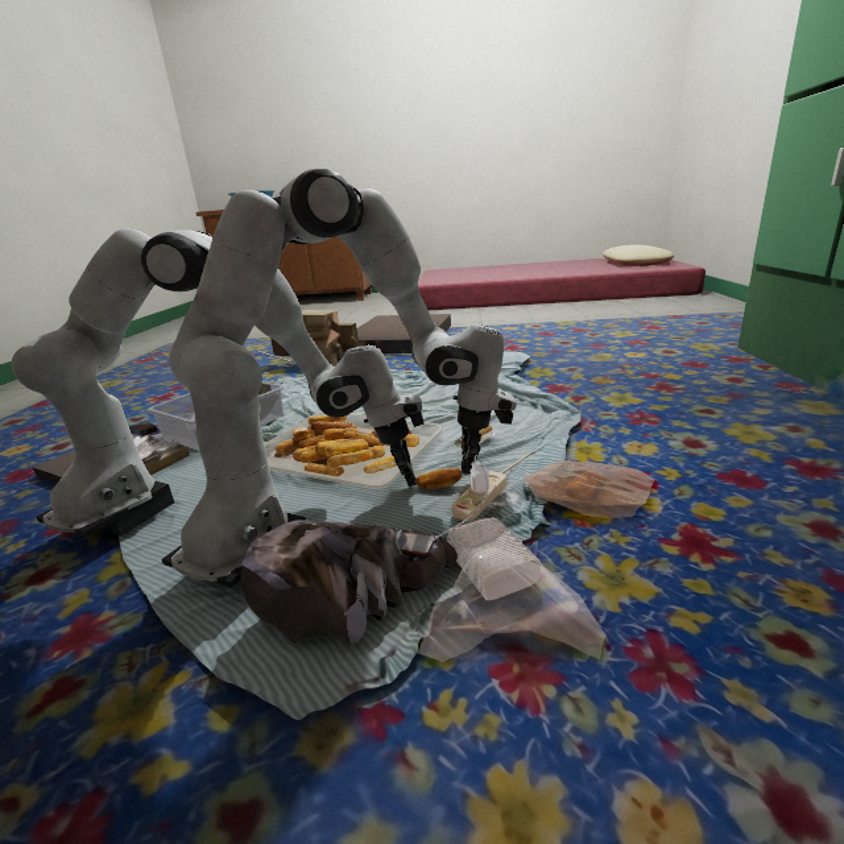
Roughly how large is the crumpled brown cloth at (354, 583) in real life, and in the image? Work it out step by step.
Physical span ≈ 30.1 cm
Edge pixels: (241, 579), (424, 587)
Apparent span = √((424 − 241)² + (587 − 579)²) = 183 px
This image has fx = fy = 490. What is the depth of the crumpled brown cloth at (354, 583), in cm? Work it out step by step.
Distance from the camera = focal length × physical span / apparent span = 490 × 30.1 / 183 = 80.6 cm
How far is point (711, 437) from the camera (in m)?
1.325
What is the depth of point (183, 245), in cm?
86.2
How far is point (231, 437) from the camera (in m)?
0.835
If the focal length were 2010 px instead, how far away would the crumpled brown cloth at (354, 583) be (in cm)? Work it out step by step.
Distance from the camera = focal length × physical span / apparent span = 2010 × 30.1 / 183 = 330.6 cm
